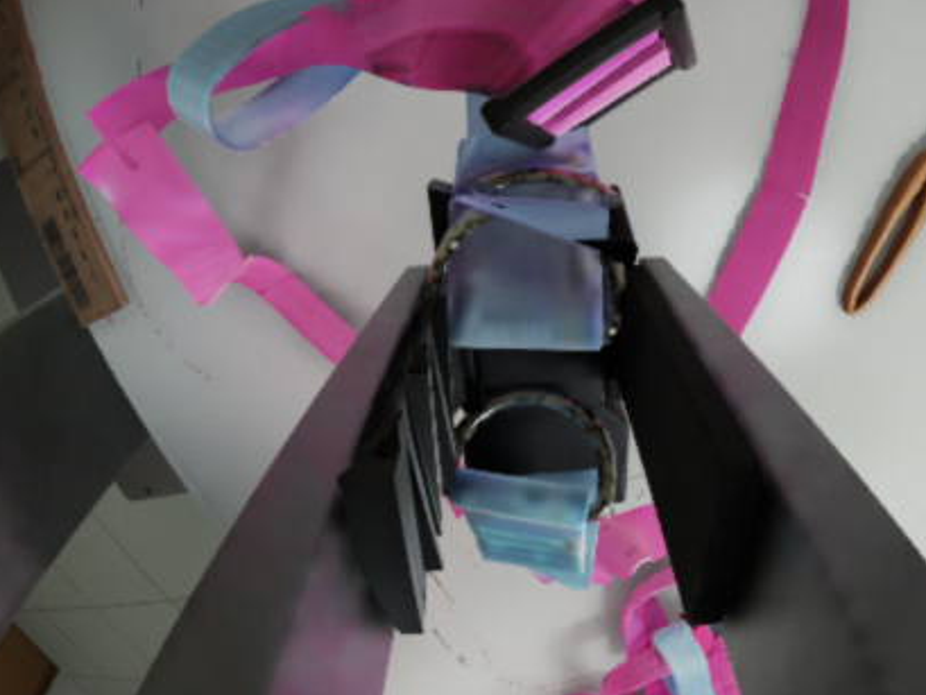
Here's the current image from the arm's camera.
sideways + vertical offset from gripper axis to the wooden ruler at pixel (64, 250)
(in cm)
Left 20.9 cm, then down 1.5 cm.
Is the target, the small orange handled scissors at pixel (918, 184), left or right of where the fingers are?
Right.
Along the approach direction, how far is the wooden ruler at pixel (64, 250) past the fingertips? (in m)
0.121 m.
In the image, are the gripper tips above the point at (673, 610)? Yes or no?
Yes.
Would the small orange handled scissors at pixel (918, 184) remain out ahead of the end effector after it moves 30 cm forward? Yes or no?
No.
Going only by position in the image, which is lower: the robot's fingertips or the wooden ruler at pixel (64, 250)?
The robot's fingertips.
